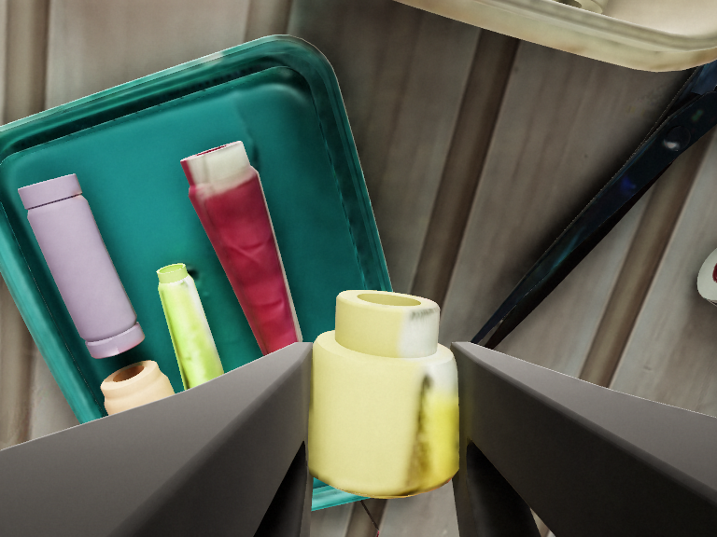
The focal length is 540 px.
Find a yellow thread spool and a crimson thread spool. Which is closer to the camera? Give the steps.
Yellow thread spool: at (383, 349), depth ≈ 6.6 cm
Crimson thread spool: at (230, 219), depth ≈ 12.1 cm
Compare the depths: 6.6 < 12.1
Closer: yellow thread spool
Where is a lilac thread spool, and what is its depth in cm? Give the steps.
Position in the image: (82, 245)
Edges: (45, 180), (119, 353)
Apparent size = √((119 − 45)² + (353 − 180)²) = 188 px
Real size ≈ 4.4 cm
Distance from the camera = focal length × real size / apparent size = 540 × 4.4 / 188 = 12.6 cm
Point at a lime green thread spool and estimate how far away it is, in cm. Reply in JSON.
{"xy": [179, 286], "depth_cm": 13.3}
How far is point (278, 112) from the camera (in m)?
0.13
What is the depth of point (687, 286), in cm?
15.6
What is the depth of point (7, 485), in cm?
2.3
